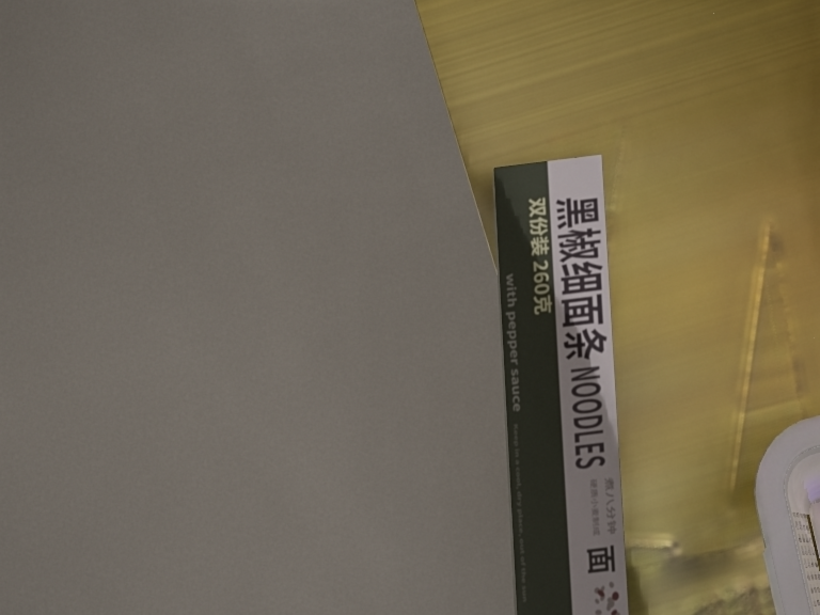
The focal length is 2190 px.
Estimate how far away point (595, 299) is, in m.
1.221
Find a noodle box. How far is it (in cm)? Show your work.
Position in the image: (572, 253)
Edges: (502, 390), (614, 384)
Span in the image = √((614 - 502)² + (390 - 384)²) = 112 px
Physical span ≈ 6.2 cm
Depth = focal length × physical span / span in the image = 2190 × 6.2 / 112 = 121.2 cm
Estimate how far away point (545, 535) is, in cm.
120.0
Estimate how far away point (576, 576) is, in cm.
119.5
